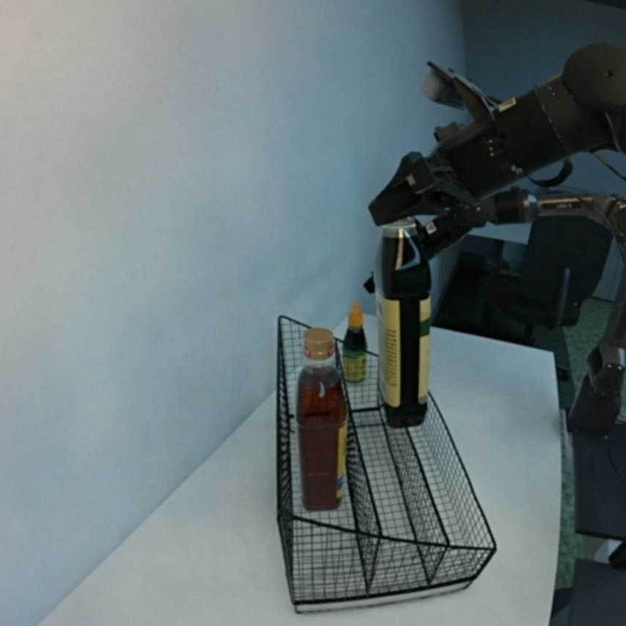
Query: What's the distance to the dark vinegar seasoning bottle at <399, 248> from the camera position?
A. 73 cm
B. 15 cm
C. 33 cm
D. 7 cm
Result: C.
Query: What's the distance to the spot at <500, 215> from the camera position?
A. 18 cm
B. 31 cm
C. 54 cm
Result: C.
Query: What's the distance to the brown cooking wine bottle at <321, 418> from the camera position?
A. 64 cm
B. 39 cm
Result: B.
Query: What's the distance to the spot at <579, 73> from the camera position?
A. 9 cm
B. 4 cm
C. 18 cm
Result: C.
